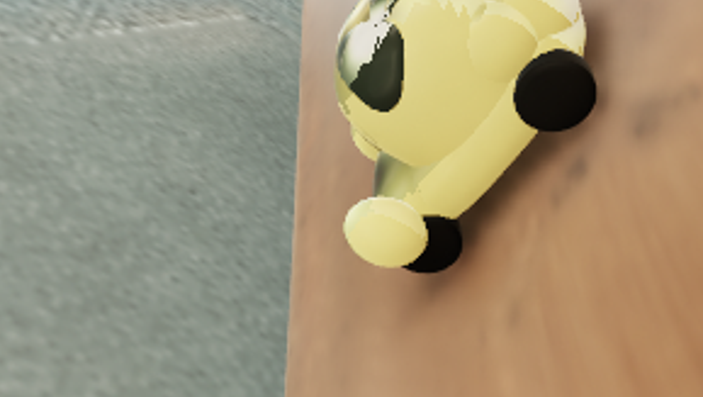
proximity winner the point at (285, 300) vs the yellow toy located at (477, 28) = yellow toy located at (477, 28)
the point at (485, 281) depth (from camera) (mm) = 118
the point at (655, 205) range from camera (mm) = 94
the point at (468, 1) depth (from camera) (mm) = 110
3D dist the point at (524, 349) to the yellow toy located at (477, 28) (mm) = 33
